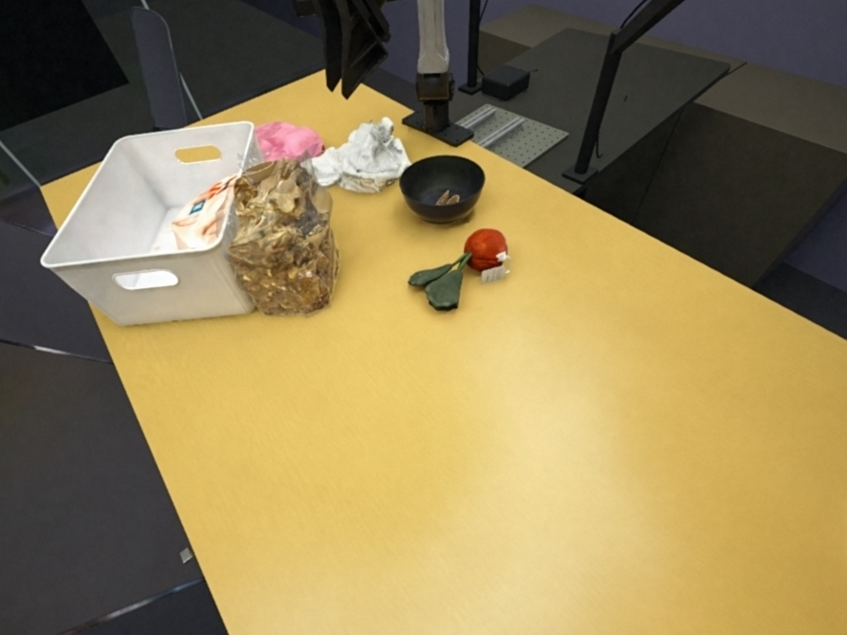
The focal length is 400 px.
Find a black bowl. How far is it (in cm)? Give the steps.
Position in the image: (420, 195)
Endpoints: (400, 189), (482, 189)
Span in pixels = 482 - 400 = 82 px
True span: about 16.5 cm
Distance from the camera = focal length * true span / span in pixels = 400 * 16.5 / 82 = 80.5 cm
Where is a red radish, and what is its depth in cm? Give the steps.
Position in the image: (491, 243)
Endpoints: (426, 297), (506, 242)
Span in pixels = sqrt((506 - 426)^2 + (297 - 242)^2) = 97 px
True span: about 17.1 cm
Distance from the camera = focal length * true span / span in pixels = 400 * 17.1 / 97 = 70.5 cm
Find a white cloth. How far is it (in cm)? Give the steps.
Position in the image: (382, 165)
Endpoints: (348, 141), (381, 191)
Span in pixels = sqrt((381 - 348)^2 + (191 - 141)^2) = 60 px
True span: about 13.9 cm
Distance from the camera = focal length * true span / span in pixels = 400 * 13.9 / 60 = 92.7 cm
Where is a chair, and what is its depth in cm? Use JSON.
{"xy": [148, 46], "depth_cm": 142.1}
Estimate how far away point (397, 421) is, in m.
0.597
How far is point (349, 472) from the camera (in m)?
0.561
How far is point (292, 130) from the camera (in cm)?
99.4
